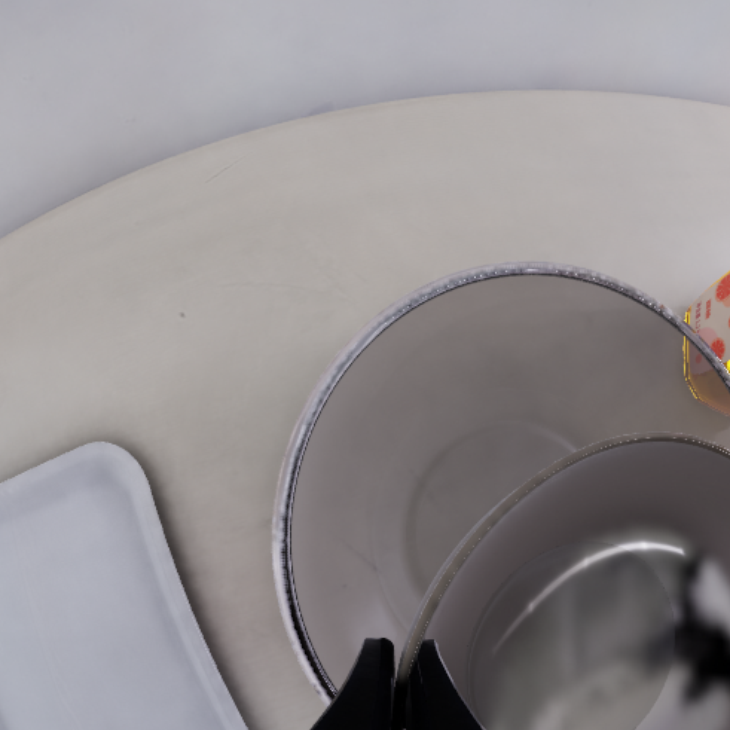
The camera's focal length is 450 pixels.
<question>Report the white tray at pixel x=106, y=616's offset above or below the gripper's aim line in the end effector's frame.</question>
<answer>2.4 inches down</answer>
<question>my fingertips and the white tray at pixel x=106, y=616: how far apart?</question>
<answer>About 7.4 inches</answer>
